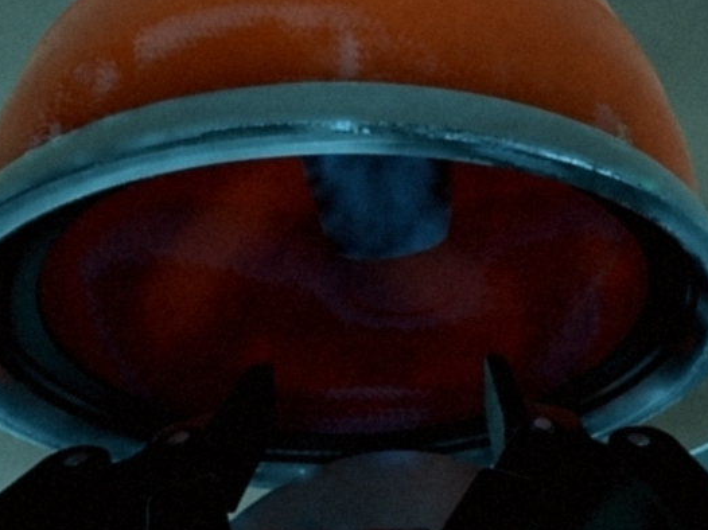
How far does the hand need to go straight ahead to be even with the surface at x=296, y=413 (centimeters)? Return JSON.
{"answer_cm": 2.6}
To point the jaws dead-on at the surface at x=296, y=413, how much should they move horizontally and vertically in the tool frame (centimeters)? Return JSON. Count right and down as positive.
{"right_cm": -3.4, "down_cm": 2.6}
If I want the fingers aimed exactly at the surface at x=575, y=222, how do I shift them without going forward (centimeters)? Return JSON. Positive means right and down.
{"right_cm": 7.2, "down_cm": -4.4}
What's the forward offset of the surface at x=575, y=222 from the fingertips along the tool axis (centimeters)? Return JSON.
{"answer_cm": 4.1}
